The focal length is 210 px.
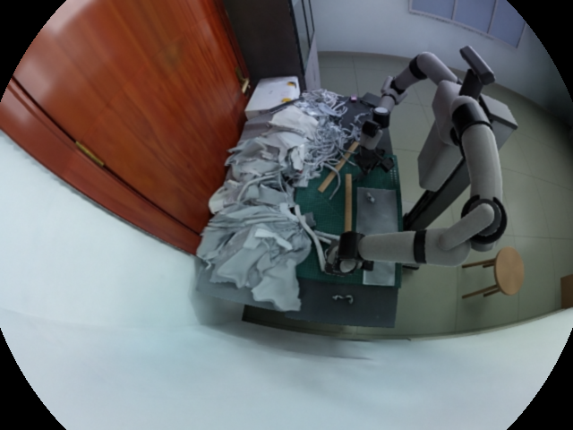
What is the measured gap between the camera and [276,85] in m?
1.084

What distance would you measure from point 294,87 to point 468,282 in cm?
186.7

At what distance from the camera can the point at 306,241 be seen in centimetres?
78.3

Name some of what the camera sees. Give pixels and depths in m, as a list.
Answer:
- light brown wooden ruler (348, 209): 0.818 m
- green cutting mat (334, 219): 0.818 m
- white cardboard box (273, 90): 1.065 m
- grey offcut (265, 196): 0.867 m

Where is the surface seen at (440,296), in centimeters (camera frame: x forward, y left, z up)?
(119.5, -113.1, -60.3)

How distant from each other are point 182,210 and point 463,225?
841 millimetres

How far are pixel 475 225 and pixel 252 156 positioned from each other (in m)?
0.895

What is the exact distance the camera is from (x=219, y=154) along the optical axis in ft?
3.164

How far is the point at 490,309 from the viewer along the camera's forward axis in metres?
1.020

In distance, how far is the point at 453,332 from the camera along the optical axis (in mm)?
1053

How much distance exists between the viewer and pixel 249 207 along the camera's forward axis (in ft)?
2.786

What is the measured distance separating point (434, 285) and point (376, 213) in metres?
1.009

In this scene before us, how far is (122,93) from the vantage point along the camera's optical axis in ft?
1.290

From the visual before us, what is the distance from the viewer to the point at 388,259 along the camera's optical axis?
369 millimetres

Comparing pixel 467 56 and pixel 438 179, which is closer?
pixel 467 56

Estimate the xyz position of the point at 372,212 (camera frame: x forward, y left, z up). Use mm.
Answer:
(796, -339, 9)

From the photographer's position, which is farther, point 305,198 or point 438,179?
point 305,198

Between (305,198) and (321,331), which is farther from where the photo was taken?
(321,331)
